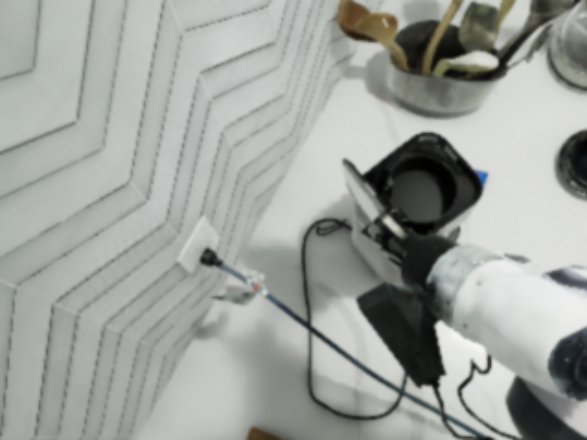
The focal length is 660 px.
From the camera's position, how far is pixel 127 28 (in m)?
0.581

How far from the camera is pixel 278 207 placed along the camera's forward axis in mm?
1279

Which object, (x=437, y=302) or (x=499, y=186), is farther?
(x=499, y=186)

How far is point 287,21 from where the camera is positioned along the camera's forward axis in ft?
3.059

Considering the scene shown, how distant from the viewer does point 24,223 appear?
57.2cm

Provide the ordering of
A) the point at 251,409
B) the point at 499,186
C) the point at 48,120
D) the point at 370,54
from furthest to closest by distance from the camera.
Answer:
the point at 370,54 → the point at 499,186 → the point at 251,409 → the point at 48,120

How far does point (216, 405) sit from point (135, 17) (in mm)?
781

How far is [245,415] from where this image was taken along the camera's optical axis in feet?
3.832

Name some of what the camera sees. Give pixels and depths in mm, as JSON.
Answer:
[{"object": "socket", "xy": [205, 238], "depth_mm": 1001}]

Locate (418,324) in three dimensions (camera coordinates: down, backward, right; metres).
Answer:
(0.108, -0.687, 0.128)

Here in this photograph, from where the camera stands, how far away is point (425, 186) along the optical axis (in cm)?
108.2

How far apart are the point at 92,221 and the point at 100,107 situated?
13.6 centimetres

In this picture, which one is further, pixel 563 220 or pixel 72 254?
pixel 563 220

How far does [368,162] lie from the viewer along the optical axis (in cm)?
129.2

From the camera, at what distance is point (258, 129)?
40.40 inches

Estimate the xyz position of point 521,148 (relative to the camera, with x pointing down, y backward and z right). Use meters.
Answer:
(-0.138, -1.276, 0.437)

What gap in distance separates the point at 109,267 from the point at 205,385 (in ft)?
1.612

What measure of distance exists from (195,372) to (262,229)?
0.955 feet
